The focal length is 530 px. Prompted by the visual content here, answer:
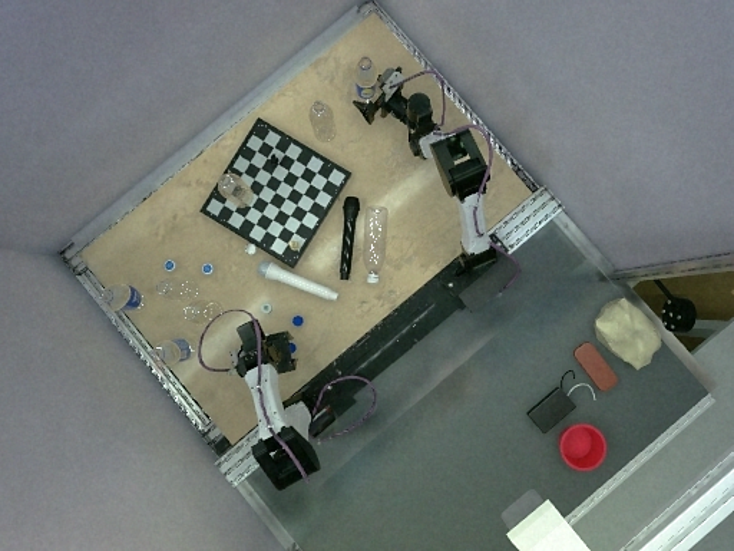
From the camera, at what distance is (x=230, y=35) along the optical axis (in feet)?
4.083

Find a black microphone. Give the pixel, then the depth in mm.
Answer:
[350, 221], 1461 mm

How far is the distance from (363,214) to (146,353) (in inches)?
28.87

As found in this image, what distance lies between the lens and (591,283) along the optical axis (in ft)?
4.823

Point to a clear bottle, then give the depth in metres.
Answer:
[118, 293], 1.302 metres

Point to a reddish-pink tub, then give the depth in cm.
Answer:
[574, 442], 144.1 cm

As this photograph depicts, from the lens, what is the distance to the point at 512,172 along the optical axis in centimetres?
150.1

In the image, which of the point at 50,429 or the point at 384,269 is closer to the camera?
the point at 50,429

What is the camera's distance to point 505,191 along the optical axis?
4.915ft

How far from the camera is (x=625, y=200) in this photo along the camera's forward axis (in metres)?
1.196

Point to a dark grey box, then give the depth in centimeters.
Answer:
(544, 416), 142.7 centimeters

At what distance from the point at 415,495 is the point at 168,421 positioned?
2.288 ft

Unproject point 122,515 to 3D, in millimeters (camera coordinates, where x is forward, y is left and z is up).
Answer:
(1007, 466, -457)

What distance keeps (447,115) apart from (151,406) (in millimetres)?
1141

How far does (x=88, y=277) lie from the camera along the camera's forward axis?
5.034 feet

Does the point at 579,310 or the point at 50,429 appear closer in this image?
the point at 50,429

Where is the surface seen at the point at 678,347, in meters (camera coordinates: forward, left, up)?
(1.453, -0.857, -0.199)

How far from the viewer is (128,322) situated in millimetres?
1515

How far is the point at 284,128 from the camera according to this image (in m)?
1.519

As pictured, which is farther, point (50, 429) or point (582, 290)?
point (582, 290)

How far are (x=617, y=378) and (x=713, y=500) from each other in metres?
0.997
